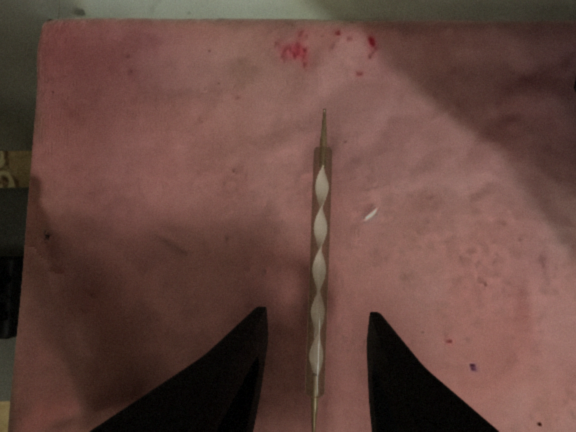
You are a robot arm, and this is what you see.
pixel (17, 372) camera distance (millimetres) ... 156
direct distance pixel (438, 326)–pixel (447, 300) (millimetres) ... 11
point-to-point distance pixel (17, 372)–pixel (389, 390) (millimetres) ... 156
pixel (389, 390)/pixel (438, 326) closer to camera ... pixel (389, 390)
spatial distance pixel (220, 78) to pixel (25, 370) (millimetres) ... 145
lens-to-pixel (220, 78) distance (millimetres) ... 157
